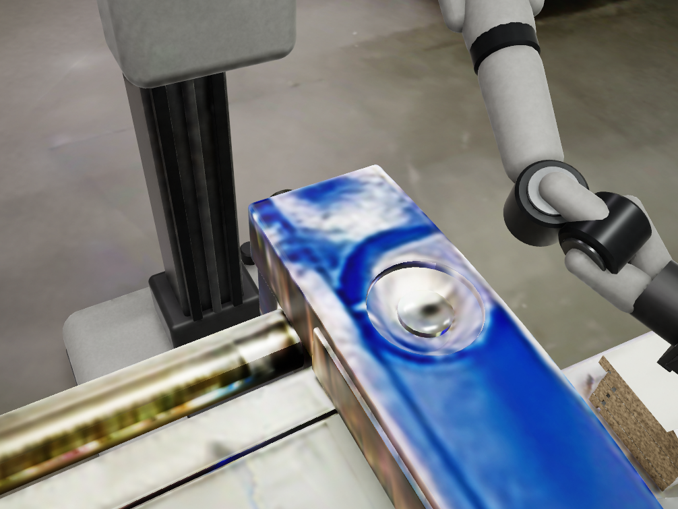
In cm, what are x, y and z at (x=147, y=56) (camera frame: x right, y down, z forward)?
(-16.4, -16.9, 54.6)

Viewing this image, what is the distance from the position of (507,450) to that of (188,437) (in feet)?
0.404

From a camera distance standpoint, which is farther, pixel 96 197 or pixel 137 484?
pixel 96 197

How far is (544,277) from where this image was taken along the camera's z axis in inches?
58.62

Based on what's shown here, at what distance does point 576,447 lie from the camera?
0.718 feet

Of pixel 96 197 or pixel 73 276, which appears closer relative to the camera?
pixel 73 276

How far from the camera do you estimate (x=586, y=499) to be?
0.678 feet

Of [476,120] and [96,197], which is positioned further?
[476,120]

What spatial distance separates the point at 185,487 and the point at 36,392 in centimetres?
111.5

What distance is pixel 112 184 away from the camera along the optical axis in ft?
5.316

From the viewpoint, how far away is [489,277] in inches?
58.23

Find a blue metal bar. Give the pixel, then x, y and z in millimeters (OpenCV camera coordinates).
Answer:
[378, 284], at (17, 13, 271)

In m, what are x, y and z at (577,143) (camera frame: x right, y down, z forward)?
(0.693, -0.321, 1.854)

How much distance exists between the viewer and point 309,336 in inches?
10.67

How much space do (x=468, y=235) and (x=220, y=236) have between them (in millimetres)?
806

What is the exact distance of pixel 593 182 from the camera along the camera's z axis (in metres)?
1.738

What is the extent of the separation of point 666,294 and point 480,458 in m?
0.369

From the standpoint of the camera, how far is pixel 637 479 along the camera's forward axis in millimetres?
212
